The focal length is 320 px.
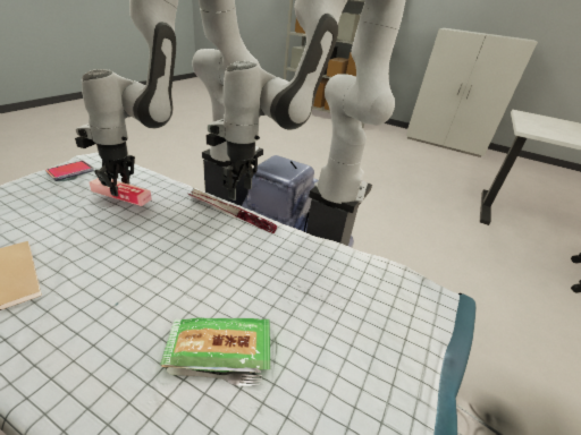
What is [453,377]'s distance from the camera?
2.096 feet

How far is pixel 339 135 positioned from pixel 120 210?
0.712m

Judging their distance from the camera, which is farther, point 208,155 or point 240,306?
point 208,155

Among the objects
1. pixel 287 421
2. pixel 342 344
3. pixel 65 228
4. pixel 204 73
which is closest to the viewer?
pixel 287 421

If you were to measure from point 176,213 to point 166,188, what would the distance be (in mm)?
159

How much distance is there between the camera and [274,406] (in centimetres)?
56.0

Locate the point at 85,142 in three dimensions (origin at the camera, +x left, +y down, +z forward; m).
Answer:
(0.567, -0.209, 0.895)

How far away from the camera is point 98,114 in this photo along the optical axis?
83.0cm

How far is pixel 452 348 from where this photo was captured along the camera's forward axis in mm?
695

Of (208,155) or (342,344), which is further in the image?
(208,155)

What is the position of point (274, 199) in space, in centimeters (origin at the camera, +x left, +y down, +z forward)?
(6.3, -6.8, 124.1)

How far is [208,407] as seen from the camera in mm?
547

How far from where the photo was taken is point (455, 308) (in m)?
0.787

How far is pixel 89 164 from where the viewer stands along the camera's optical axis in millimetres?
1168

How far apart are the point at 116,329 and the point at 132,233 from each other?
0.319 meters

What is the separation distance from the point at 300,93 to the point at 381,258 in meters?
0.505

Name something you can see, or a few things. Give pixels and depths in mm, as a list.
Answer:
- red rectangular box [57,173]: 1099 mm
- folding fan [241,214]: 1002 mm
- toothpaste box [133,197]: 969 mm
- fork [230,377]: 591 mm
- green snack bag [244,340]: 628 mm

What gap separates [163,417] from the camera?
528 millimetres
